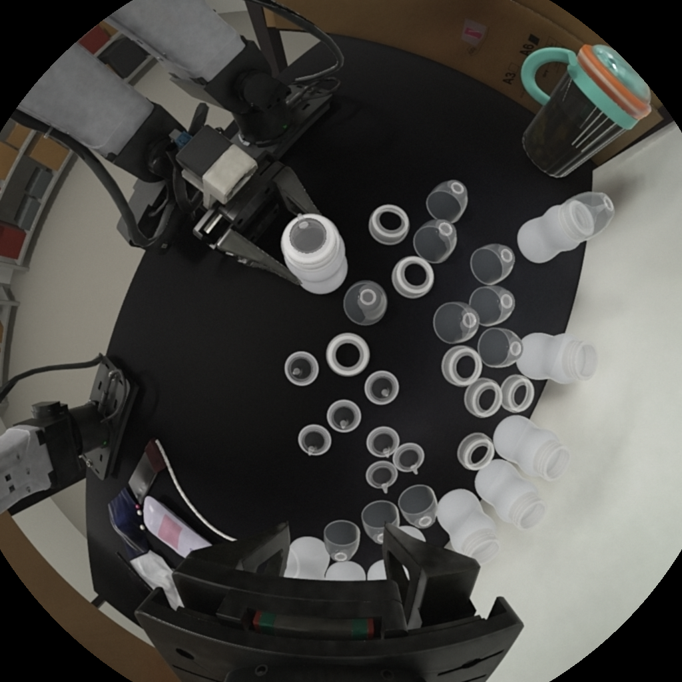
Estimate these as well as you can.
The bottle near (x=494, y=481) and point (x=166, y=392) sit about 15.7 inches from each other.
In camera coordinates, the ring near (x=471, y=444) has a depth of 10.5 inches.
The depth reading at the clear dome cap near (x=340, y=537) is 10.1 inches.
